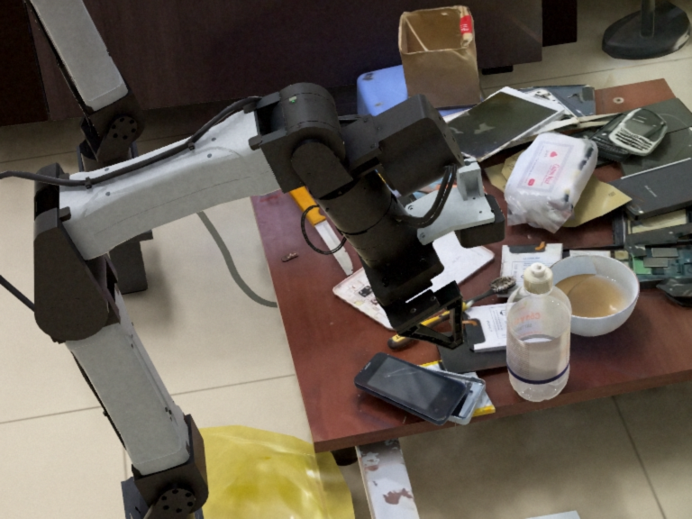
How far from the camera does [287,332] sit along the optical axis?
6.459 feet

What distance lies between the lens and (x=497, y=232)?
1.497m

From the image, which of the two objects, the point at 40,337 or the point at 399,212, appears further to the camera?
the point at 40,337

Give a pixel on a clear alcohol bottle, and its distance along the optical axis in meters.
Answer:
[548, 351], 1.792 meters

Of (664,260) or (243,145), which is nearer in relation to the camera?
(243,145)

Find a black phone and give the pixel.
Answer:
[428,400]

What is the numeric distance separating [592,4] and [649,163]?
2.386ft

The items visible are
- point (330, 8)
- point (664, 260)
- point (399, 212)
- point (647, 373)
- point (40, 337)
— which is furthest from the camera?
point (330, 8)

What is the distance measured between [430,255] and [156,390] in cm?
29.0

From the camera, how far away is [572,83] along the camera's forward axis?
8.591 feet

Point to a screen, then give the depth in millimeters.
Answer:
[493,118], 2220 millimeters

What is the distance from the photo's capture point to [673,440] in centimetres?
198.3

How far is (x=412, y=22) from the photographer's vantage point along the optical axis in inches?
92.65

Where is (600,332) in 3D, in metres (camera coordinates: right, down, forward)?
(0.285, 0.082, 1.895)

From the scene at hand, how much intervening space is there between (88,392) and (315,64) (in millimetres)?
618

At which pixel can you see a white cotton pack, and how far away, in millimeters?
(540, 185), 2051 millimeters

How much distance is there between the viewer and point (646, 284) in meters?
1.979

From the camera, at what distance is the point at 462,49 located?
2.263 metres

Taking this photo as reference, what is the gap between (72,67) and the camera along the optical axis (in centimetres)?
203.9

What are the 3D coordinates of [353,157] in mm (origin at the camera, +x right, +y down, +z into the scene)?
(6, -86, 1416)

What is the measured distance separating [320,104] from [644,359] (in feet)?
2.148
